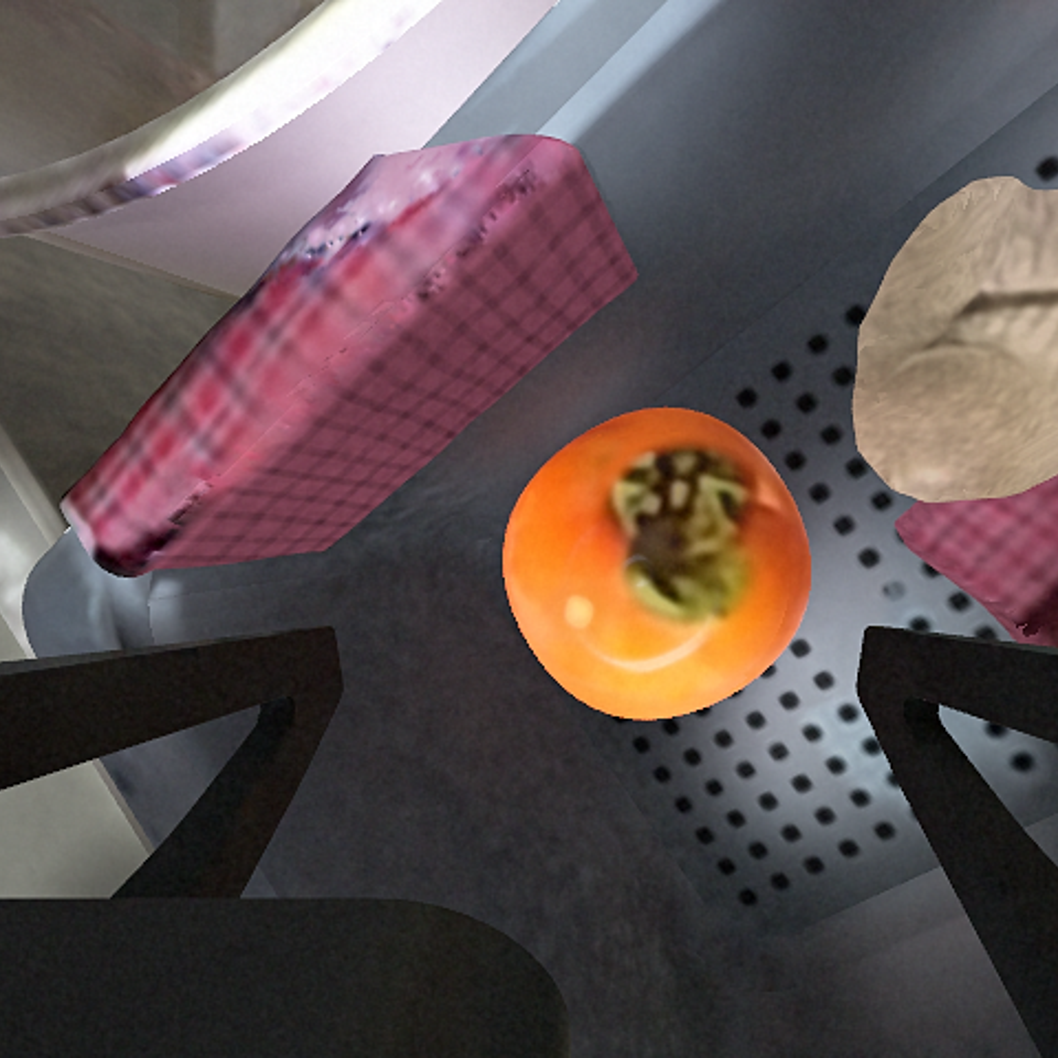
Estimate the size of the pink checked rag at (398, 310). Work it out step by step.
True size ~ 11.5 cm
Endpoints: (103, 570), (579, 152)
Size in the image = sqrt((579 - 103)**2 + (570 - 152)**2) = 633 px
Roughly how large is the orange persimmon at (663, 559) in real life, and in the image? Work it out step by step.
True size ~ 7.3 cm
Endpoints: (522, 630), (791, 496)
Size in the image = sqrt((791 - 522)**2 + (630 - 496)**2) = 301 px
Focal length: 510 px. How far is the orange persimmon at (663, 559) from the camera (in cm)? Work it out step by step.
Depth = focal length * true size / size in the image = 510 * 7.3 / 301 = 12.4 cm
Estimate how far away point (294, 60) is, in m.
0.06
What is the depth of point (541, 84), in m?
0.07
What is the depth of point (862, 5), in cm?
8.6
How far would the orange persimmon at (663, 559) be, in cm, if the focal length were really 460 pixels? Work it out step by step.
Depth = focal length * true size / size in the image = 460 * 7.3 / 301 = 11.2 cm
